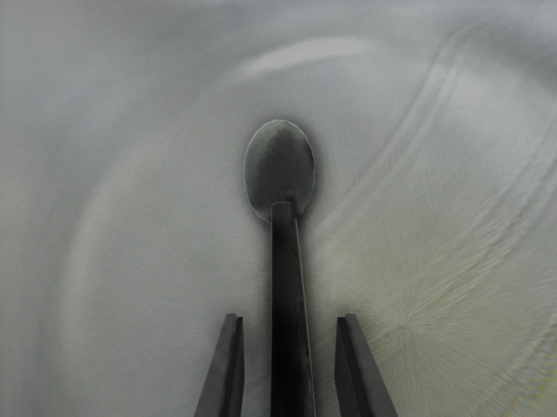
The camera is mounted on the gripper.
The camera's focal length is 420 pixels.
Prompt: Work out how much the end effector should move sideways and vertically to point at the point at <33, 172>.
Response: Left by 10.8 cm / up by 6.1 cm

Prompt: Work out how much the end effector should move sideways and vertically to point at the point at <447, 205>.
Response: Right by 7.3 cm / up by 4.3 cm

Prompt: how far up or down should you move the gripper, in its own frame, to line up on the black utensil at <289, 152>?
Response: Up by 6.7 cm

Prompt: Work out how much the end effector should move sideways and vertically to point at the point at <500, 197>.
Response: Right by 9.8 cm / up by 4.6 cm

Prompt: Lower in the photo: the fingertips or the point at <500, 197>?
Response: The fingertips

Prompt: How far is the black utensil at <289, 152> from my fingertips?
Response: Approximately 8.5 cm

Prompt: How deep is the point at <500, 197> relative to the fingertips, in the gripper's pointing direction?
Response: Approximately 4.9 cm

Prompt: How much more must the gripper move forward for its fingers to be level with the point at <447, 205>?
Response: Approximately 4.7 cm

